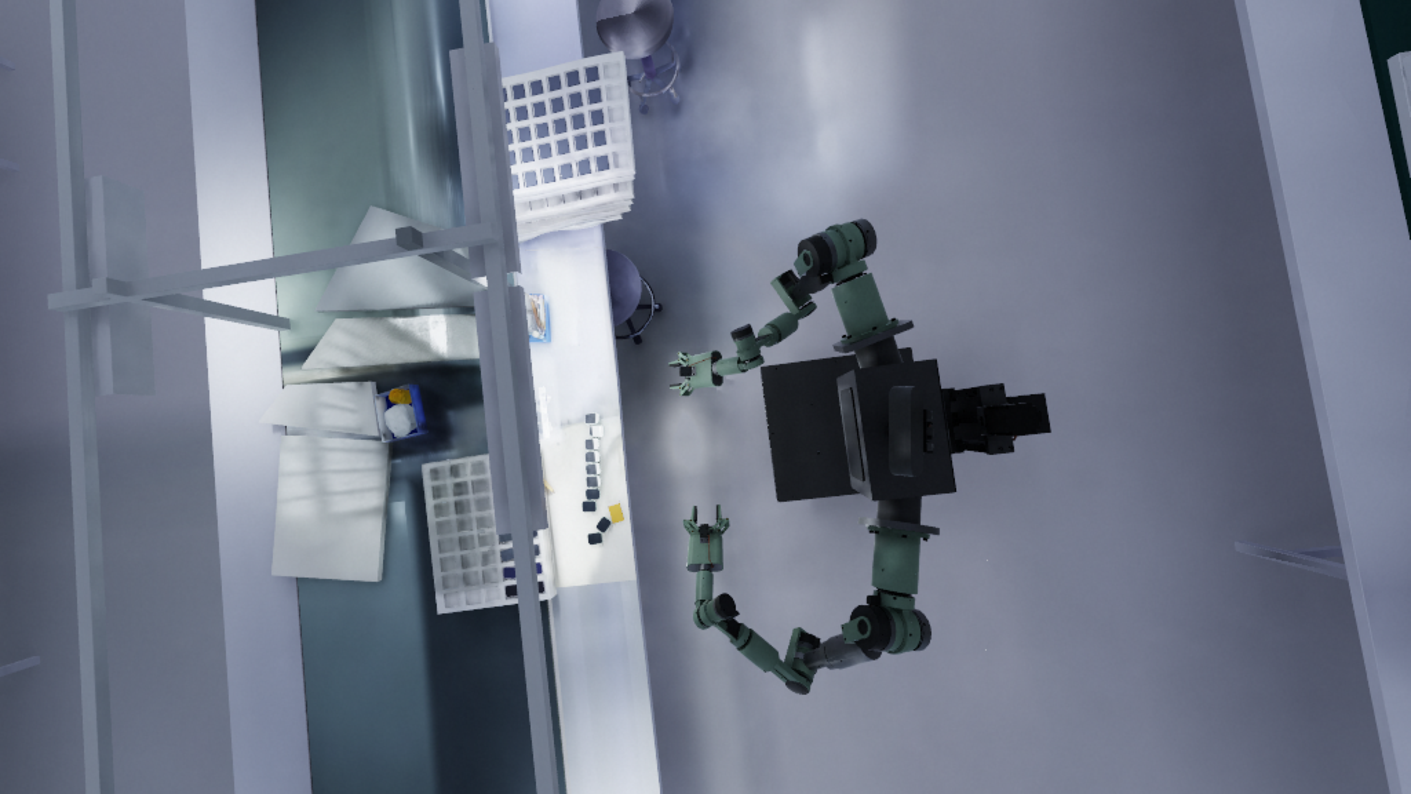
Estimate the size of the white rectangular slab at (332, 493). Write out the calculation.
True size: about 45.8 cm
Opposite edges: (327, 578), (336, 438)
Size in pixels = sqrt((336 - 327)^2 + (578 - 438)^2) = 140 px
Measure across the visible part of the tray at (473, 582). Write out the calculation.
True size: about 46.8 cm
Opposite edges: (461, 457), (478, 609)
Size in pixels = sqrt((478 - 461)^2 + (609 - 457)^2) = 153 px
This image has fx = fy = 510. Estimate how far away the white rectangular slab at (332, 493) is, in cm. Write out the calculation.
Distance = focal length * true size / size in pixels = 510 * 45.8 / 140 = 166.8 cm
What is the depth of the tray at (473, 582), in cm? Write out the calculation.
Distance = focal length * true size / size in pixels = 510 * 46.8 / 153 = 156.0 cm
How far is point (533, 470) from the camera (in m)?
1.233
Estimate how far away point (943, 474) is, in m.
1.022
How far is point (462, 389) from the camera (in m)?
1.686
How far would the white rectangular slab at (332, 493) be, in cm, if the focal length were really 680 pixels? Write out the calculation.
Distance = focal length * true size / size in pixels = 680 * 45.8 / 140 = 222.5 cm
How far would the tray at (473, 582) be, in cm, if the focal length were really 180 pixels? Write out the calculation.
Distance = focal length * true size / size in pixels = 180 * 46.8 / 153 = 55.1 cm
